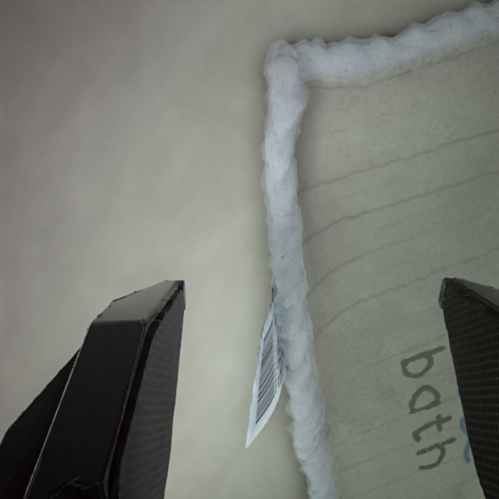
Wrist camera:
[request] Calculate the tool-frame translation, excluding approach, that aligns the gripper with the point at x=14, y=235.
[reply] Left 0.070 m and down 0.010 m.
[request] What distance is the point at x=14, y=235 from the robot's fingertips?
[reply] Roughly 0.080 m.
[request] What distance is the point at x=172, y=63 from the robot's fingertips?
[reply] Roughly 0.069 m.
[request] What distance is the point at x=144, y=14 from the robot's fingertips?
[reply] Roughly 0.077 m.
